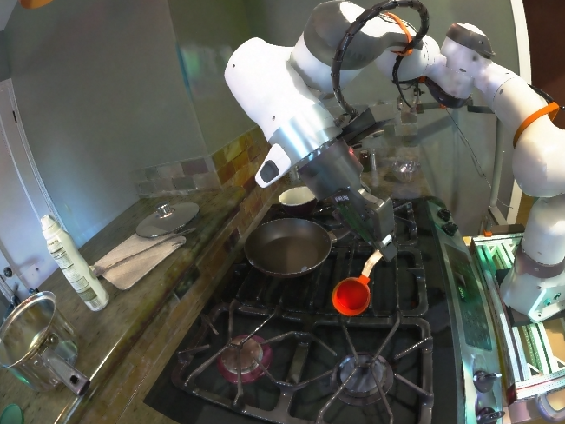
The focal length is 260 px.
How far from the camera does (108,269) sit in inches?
19.96

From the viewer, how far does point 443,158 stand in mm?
983

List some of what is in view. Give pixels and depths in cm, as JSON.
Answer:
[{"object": "light tan rectangle", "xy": [132, 273], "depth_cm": 47.7}, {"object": "grate", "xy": [338, 274], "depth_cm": 56.9}, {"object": "grey lid", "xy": [172, 221], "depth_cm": 61.4}, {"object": "red measuring cup", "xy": [358, 291], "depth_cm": 36.3}, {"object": "dark pan", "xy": [285, 248], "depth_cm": 64.0}, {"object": "silver metal pot", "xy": [44, 349], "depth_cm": 22.2}]

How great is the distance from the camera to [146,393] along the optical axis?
404 mm

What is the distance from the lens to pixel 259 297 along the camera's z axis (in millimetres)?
529

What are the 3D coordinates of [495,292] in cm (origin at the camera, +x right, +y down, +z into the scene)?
(51.5, 20.5, 46.9)

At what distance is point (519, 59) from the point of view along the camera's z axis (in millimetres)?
616

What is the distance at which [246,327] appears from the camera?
0.527 m

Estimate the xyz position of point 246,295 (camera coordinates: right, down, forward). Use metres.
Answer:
(-0.087, 0.204, 0.612)

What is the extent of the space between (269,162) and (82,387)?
342 millimetres

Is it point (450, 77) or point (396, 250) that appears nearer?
point (396, 250)

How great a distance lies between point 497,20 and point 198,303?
1464 millimetres

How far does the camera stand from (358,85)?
0.949 metres

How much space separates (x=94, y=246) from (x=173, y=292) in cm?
34.7

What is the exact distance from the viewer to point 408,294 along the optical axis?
498 mm

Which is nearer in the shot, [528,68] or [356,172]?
[356,172]

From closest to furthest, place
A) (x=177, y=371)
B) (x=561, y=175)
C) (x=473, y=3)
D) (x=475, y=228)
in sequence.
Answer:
(x=561, y=175)
(x=177, y=371)
(x=473, y=3)
(x=475, y=228)

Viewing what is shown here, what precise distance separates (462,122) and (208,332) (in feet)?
3.851
